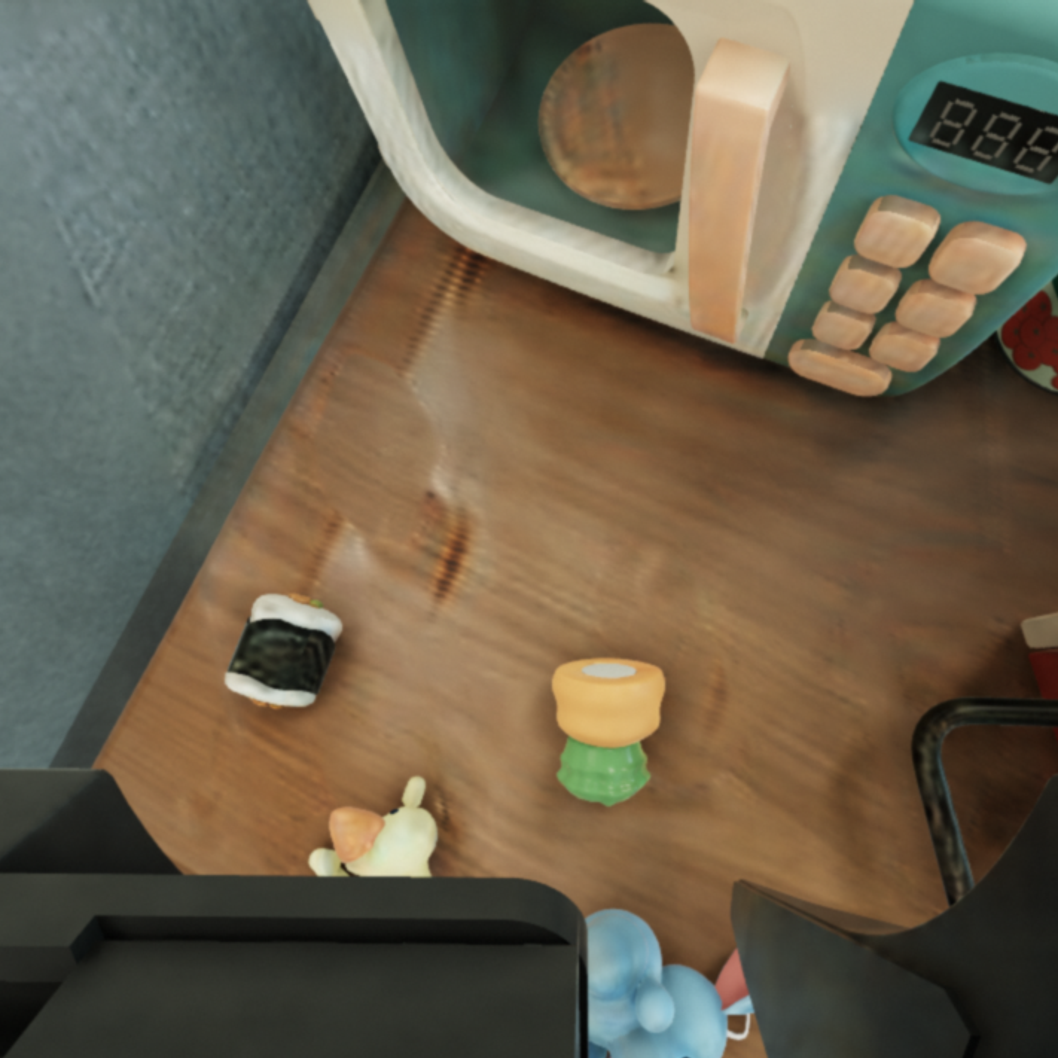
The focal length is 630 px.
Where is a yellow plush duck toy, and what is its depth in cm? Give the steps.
Location: (381, 850)
Endpoints: (328, 826), (435, 826)
Span in pixels = 435 - 328 = 107 px
Real span ≈ 3.6 cm
Depth = focal length × real span / span in pixels = 630 × 3.6 / 107 = 21.2 cm
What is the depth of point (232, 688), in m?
0.225
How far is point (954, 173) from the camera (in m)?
0.140
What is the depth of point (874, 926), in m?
0.092
